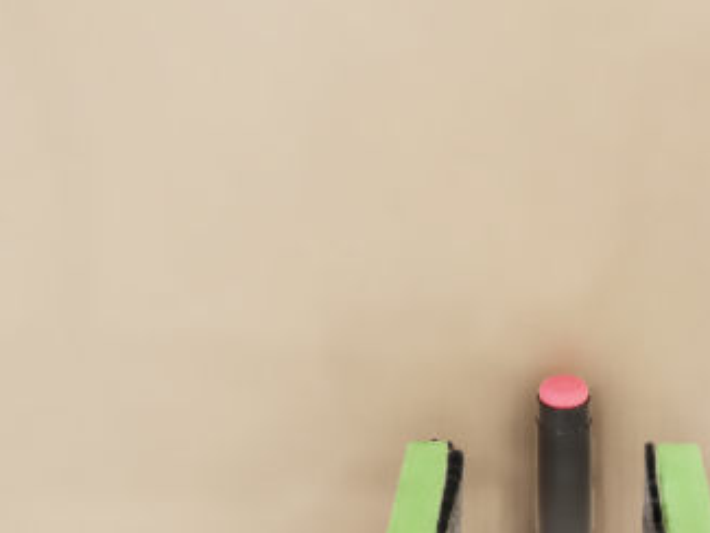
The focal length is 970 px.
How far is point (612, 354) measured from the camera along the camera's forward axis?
0.537 feet

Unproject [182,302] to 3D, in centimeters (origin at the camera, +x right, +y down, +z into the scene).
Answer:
(-2.8, 0.7, 17.4)

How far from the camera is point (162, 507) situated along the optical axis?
194 mm

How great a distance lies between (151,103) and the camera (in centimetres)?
16.1

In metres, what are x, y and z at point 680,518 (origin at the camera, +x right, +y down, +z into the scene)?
(0.047, 0.036, 0.132)

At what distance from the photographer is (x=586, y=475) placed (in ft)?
0.539

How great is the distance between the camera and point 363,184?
16.0 cm

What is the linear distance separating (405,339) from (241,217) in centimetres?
3.4

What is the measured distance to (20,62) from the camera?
0.531ft

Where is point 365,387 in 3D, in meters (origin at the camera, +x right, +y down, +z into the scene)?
(0.002, 0.022, 0.175)

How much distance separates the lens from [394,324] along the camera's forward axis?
0.554 feet

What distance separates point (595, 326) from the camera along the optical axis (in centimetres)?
16.2

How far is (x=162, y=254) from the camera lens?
0.171 metres
